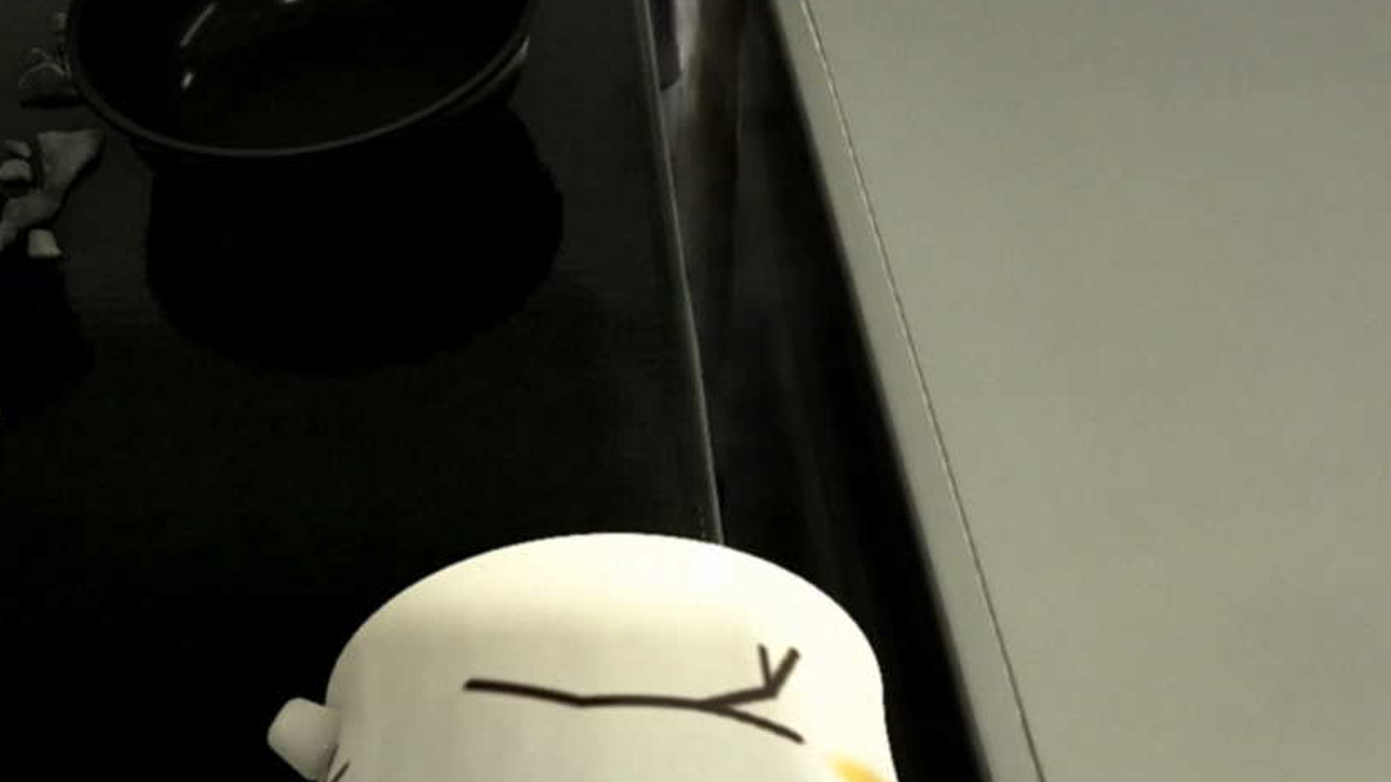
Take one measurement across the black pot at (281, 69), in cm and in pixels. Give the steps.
Real span ≈ 15.9 cm
Edge pixels: (69, 74), (541, 7)
Apparent span = √((541 - 69)² + (74 - 7)²) = 477 px
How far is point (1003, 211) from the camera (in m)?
0.53
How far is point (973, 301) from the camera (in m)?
0.50
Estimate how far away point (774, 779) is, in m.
0.14
